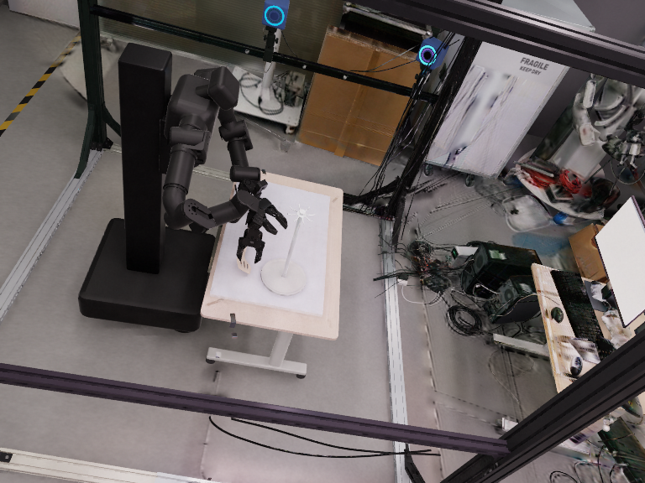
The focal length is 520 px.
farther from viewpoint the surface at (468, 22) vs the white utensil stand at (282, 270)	the white utensil stand at (282, 270)
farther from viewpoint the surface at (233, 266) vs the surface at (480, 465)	the surface at (233, 266)
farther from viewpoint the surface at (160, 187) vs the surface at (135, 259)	the surface at (135, 259)
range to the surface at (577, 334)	8.5 ft
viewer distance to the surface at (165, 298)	8.5 ft
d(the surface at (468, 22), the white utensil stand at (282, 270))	5.9 ft
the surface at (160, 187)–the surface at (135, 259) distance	1.7 ft
